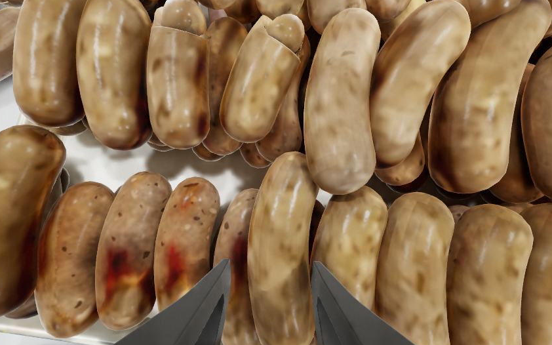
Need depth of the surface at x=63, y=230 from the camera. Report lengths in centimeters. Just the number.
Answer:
12.8
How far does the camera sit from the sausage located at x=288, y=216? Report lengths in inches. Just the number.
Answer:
4.3
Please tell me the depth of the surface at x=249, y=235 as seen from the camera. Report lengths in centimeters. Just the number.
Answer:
11.5
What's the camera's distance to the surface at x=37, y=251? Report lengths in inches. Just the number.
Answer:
5.0
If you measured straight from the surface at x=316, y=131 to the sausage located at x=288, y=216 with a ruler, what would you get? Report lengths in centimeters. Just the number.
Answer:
4.3
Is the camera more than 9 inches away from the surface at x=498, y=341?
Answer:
No.
